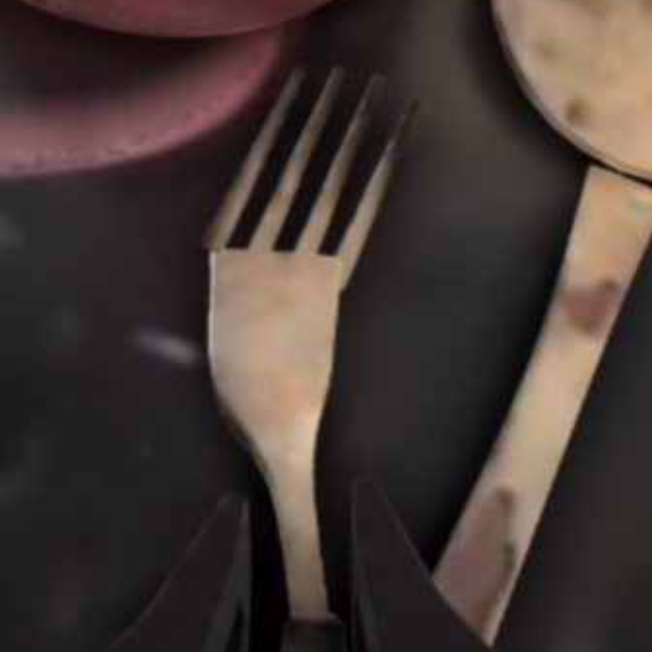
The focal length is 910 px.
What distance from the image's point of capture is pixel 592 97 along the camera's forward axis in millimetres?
158

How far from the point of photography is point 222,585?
102 millimetres

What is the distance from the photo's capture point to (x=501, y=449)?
0.462 ft

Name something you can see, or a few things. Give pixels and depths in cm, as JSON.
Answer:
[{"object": "fork", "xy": [280, 342], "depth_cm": 15.1}]

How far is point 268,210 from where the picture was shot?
0.506 feet

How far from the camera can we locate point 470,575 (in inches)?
5.35

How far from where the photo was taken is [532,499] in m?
0.139

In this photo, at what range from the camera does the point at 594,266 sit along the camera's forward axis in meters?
0.151

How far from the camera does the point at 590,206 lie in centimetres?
15.5
